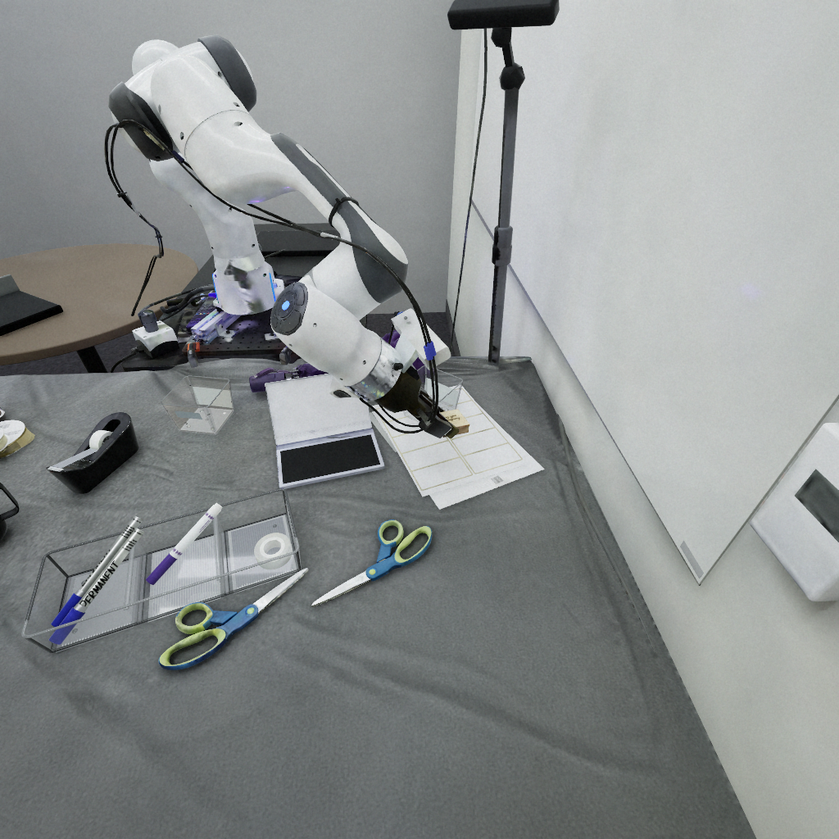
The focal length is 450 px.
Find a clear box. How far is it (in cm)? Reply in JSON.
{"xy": [215, 404], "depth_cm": 88.3}
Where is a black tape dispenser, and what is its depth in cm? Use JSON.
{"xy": [115, 449], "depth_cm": 82.3}
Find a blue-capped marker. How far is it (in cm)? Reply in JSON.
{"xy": [109, 556], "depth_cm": 63.4}
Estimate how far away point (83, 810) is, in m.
0.462
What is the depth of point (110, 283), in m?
1.554
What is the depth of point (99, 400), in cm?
100.3
